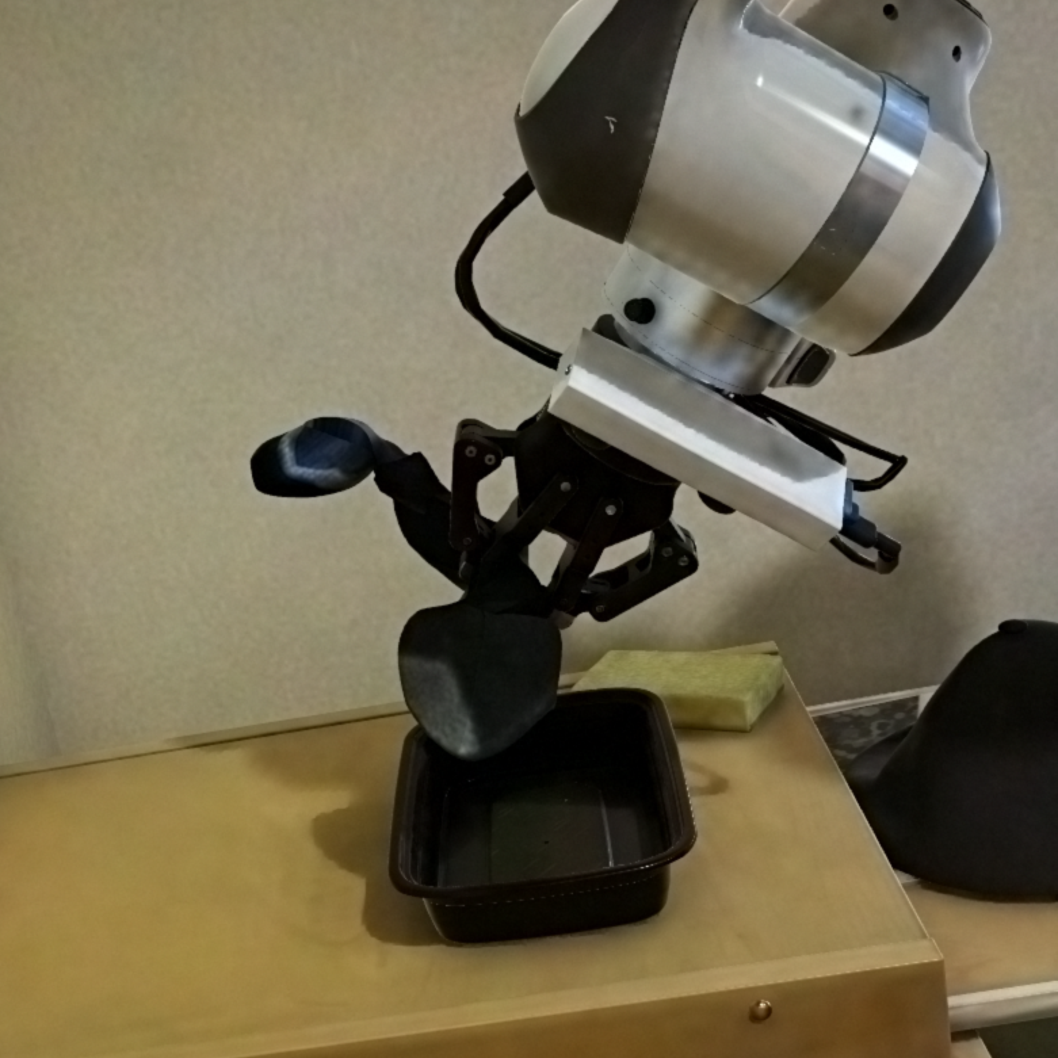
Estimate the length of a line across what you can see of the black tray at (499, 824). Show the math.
Actual size ≈ 15.2 cm
Edge pixels: (388, 843), (689, 793)
Size in the image = √((689 - 388)² + (843 - 793)²) = 305 px
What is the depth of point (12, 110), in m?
1.091
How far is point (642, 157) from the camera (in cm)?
57.7
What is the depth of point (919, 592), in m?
1.150
